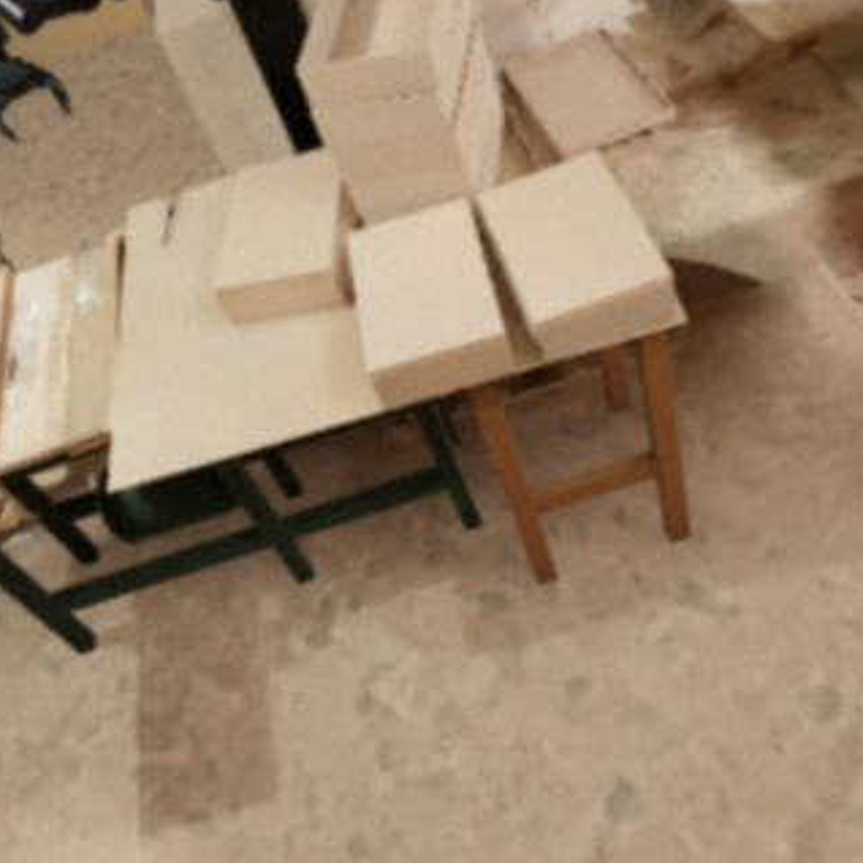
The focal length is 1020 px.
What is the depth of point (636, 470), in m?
2.126
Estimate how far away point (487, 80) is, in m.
2.016
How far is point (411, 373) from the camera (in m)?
1.668
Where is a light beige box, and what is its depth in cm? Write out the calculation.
Pixel: (381, 33)
Edge pixels: (307, 35), (455, 12)
Apparent size = √((455 - 307)² + (35 - 12)²) = 150 px
True size ≈ 26.6 cm
Depth = focal length · true size / apparent size = 1020 · 26.6 / 150 = 180.9 cm
